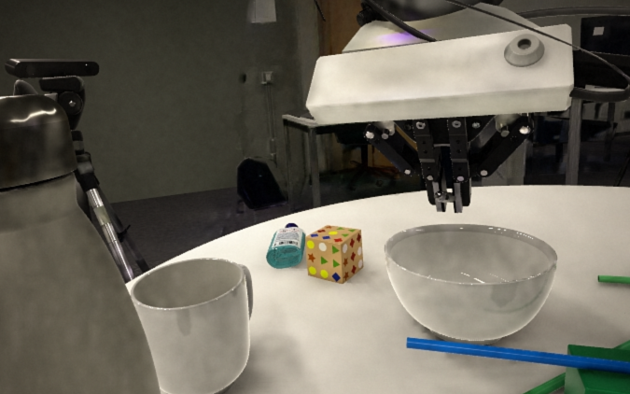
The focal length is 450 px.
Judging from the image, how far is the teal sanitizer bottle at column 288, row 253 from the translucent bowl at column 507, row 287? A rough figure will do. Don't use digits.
Thirty-one centimetres.
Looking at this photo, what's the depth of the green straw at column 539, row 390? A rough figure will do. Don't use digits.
Thirty-five centimetres.
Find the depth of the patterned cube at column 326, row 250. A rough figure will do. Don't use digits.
Fifty-five centimetres.
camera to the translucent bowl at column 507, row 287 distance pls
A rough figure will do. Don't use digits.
Thirty-six centimetres.
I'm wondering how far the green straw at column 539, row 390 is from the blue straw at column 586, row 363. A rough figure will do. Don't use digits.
Six centimetres.
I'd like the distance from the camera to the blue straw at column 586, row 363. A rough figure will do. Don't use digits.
Thirty centimetres.
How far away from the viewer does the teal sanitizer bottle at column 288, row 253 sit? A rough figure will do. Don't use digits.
Sixty centimetres.
